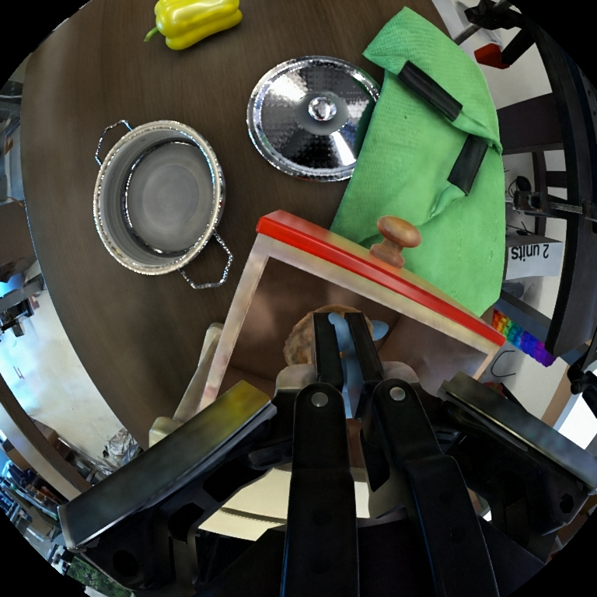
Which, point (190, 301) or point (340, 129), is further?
point (190, 301)

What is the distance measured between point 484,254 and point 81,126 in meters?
0.369

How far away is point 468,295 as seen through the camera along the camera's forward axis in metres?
0.180

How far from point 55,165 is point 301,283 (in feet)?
0.865

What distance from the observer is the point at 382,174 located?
5.58 inches

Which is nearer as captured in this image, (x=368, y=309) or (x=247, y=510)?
(x=247, y=510)

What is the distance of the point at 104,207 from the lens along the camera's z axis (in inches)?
5.18

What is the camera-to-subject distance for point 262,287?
0.163m

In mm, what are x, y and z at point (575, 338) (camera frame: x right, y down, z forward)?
(362, 52, 179)

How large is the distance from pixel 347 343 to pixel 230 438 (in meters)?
0.053

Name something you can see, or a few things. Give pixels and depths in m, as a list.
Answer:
- silver pot [159, 159]: 0.143 m

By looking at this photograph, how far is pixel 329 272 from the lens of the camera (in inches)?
2.92

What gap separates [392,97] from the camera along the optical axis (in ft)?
0.384

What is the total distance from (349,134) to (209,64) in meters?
0.118

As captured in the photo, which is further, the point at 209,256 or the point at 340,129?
the point at 209,256

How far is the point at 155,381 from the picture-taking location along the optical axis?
0.216 m

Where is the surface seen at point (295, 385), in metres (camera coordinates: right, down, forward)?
(-0.001, 0.025, 0.069)

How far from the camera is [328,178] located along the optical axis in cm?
14.9
